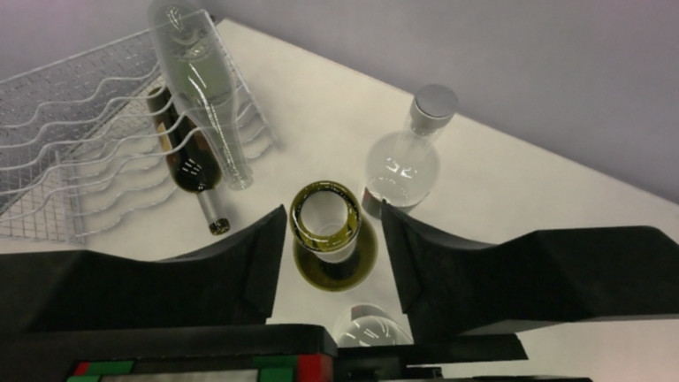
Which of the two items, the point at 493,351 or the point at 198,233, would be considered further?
the point at 198,233

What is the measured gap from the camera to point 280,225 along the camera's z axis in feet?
0.455

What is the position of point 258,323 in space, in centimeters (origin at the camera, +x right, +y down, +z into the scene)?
(-3.9, 6.4, 10.5)

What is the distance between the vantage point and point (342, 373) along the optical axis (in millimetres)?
63

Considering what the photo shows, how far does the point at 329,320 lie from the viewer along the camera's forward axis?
0.325 m

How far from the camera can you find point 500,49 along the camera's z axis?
13.09 inches

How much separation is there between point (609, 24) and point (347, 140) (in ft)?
1.194

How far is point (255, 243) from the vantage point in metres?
0.099

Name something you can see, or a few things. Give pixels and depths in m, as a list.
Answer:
- green wine bottle [332, 216]: 0.130 m
- wire wine rack [76, 191]: 0.404 m
- open clear bottle [182, 48]: 0.264 m

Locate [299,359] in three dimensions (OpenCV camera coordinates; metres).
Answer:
(-0.005, 0.020, 0.026)

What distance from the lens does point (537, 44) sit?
307 millimetres

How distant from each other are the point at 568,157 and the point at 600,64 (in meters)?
0.192

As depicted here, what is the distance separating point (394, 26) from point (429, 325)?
458mm

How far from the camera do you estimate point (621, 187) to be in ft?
1.275

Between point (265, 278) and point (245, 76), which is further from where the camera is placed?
point (245, 76)

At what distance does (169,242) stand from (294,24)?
51.2cm

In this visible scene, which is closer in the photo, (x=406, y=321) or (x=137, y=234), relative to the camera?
(x=406, y=321)

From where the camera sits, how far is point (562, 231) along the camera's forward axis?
36 millimetres
